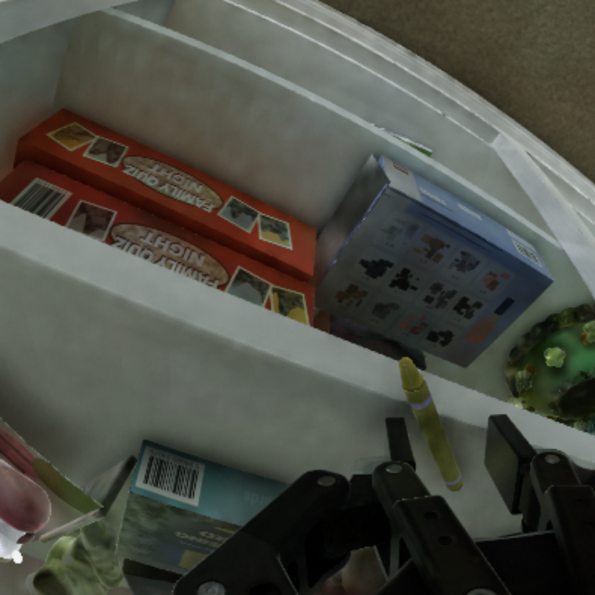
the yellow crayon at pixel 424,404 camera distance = 5.8 inches
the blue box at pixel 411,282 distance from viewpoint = 15.8 inches
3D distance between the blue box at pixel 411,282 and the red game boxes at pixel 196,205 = 7.7 inches
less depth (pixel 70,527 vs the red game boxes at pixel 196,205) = pixel 70,527
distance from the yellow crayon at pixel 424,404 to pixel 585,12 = 31.5 inches
